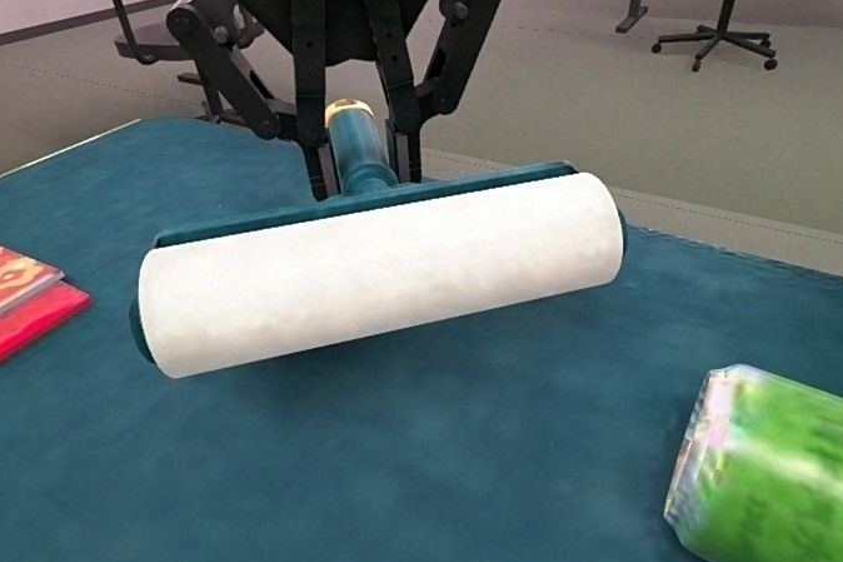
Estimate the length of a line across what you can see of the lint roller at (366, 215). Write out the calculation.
Real size ≈ 16.3 cm
Edges: (142, 265), (576, 169)
Apparent size = sqrt((576 - 142)^2 + (265 - 169)^2) = 444 px
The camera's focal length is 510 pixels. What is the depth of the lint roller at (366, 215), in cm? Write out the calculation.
Depth = focal length * real size / apparent size = 510 * 16.3 / 444 = 18.7 cm
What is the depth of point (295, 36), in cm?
19.6
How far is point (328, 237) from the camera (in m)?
0.167
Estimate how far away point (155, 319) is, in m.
0.152
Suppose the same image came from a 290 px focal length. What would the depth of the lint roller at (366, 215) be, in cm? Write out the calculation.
Depth = focal length * real size / apparent size = 290 * 16.3 / 444 = 10.6 cm
